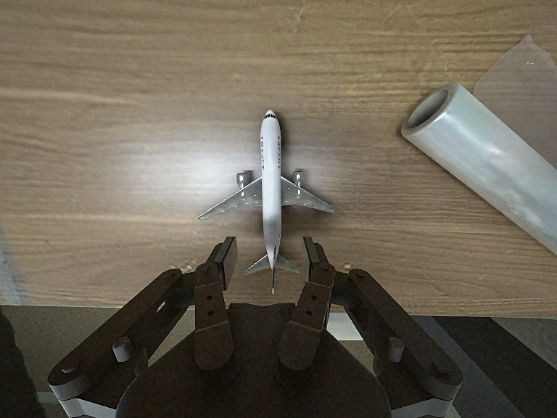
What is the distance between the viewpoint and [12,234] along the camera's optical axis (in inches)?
8.01

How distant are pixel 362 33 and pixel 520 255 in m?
0.273

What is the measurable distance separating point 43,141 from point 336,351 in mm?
275

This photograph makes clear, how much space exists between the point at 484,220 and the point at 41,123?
1.377 ft

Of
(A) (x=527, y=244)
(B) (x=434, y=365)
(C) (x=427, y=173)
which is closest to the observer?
(B) (x=434, y=365)

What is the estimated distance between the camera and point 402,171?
189 mm

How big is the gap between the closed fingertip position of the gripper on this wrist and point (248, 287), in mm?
88

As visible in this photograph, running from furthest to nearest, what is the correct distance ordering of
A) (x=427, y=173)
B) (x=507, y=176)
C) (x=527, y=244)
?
(x=527, y=244) > (x=427, y=173) > (x=507, y=176)

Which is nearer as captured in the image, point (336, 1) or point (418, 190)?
point (336, 1)

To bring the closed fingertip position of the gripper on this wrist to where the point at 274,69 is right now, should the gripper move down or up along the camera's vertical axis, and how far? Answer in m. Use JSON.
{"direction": "up", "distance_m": 0.145}

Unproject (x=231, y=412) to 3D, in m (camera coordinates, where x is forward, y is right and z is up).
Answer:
(0.058, -0.013, -0.058)

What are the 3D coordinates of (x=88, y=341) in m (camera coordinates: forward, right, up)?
(0.076, -0.072, -0.050)

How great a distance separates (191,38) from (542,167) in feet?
0.915

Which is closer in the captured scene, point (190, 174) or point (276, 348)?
point (276, 348)

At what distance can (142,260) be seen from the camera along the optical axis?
21.3cm

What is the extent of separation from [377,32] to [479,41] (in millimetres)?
82

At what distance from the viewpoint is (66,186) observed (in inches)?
7.49

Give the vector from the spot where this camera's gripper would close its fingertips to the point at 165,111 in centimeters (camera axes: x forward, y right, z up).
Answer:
(1.2, -8.9, 11.5)

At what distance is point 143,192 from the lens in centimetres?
19.3

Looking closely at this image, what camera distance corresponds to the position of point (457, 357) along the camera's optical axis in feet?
1.413

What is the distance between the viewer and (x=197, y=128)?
0.581 feet

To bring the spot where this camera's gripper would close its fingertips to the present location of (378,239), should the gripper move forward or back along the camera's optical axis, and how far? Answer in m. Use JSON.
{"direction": "forward", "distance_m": 0.048}

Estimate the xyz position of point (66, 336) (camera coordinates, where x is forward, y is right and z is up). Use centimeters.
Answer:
(132.3, -138.3, -83.0)

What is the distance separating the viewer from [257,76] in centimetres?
16.6

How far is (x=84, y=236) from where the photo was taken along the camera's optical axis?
0.205 metres

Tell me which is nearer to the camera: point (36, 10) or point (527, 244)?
point (36, 10)

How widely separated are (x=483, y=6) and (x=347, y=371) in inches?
10.31
